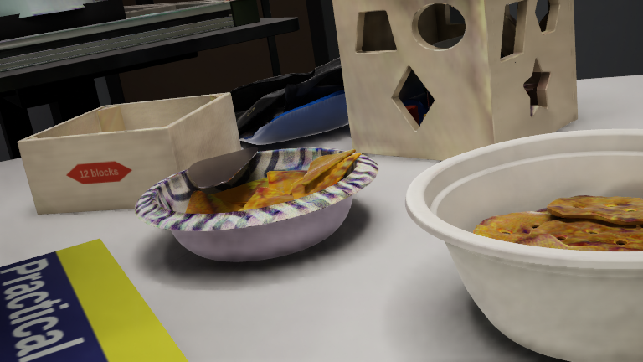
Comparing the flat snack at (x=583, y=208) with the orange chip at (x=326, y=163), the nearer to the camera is the flat snack.
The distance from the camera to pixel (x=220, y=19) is 93 centimeters.
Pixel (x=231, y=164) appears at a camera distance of 44 centimeters.
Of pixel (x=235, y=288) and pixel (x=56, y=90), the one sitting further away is pixel (x=56, y=90).
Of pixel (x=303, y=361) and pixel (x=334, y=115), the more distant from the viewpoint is pixel (x=334, y=115).
